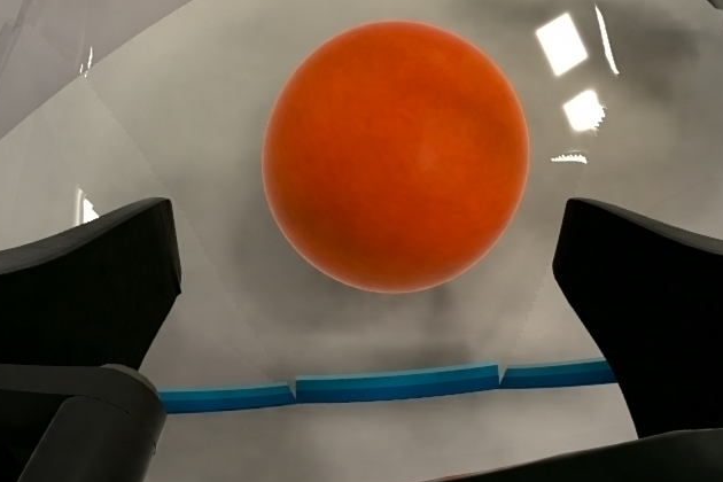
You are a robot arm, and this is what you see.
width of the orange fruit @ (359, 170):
6.5 cm.
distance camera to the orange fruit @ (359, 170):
9.4 cm.
